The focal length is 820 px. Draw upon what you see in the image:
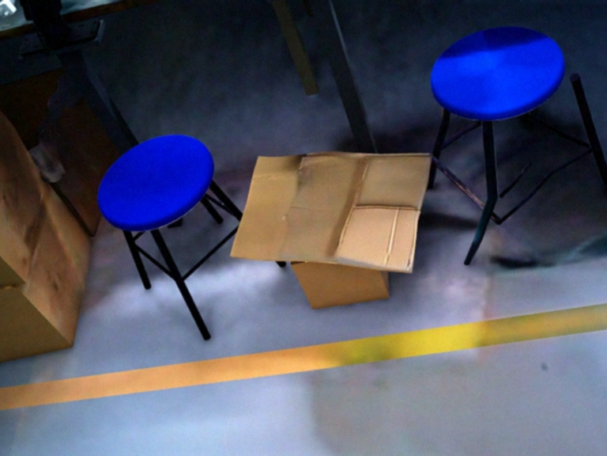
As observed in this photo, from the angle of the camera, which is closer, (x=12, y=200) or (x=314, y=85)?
(x=12, y=200)

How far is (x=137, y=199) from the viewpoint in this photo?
1.927 meters

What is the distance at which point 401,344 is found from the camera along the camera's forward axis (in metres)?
1.954

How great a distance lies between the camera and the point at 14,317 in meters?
2.124

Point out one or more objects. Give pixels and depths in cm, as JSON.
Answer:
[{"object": "brown cardboard box", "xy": [380, 191], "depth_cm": 197.8}]

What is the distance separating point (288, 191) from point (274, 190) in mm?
37

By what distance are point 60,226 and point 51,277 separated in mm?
171

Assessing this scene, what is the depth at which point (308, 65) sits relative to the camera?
2.542 m

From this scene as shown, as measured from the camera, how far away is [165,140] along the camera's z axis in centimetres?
203.3

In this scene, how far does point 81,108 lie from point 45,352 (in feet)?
2.455

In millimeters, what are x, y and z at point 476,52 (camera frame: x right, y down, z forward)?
(406, -409, 1911)

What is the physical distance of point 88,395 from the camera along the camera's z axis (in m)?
2.125

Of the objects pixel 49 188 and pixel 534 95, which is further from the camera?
pixel 49 188

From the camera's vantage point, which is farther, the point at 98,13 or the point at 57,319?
the point at 57,319

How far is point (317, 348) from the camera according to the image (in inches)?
79.32

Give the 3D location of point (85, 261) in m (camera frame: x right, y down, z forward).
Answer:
(-0.645, 0.100, 2.415)

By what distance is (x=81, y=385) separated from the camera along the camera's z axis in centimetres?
215.0

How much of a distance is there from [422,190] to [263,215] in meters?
0.396
